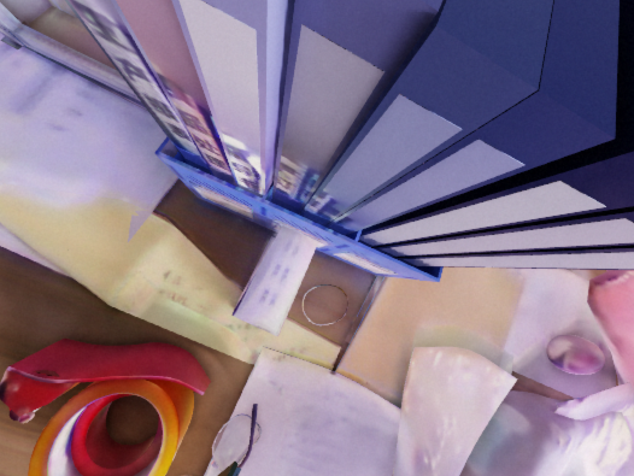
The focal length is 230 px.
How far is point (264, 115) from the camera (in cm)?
9.7
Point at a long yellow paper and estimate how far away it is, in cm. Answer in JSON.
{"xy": [88, 225], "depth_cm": 28.5}
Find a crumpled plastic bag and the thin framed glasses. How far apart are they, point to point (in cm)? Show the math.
Crumpled plastic bag: pixel (456, 377), depth ≈ 32.6 cm
Thin framed glasses: pixel (240, 425), depth ≈ 27.7 cm
Difference in the image plane ≈ 28.3 cm
Depth difference = 32.6 - 27.7 = 4.9 cm
Straight-line distance = sqrt(difference in the image plane^2 + depth difference^2) = sqrt(28.3^2 + 4.9^2) = 28.7 cm
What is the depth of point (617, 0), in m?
0.076
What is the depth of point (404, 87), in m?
0.068
